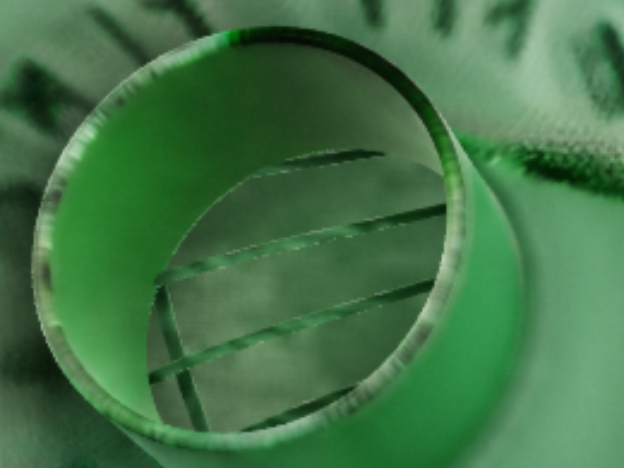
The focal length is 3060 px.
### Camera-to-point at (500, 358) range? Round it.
29 centimeters

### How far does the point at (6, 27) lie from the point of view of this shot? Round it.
32 centimeters

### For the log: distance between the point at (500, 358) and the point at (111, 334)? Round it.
4 centimeters

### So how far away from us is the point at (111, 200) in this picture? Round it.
30 centimeters

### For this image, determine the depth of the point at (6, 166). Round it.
32 centimeters

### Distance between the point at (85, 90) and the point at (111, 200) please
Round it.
2 centimeters

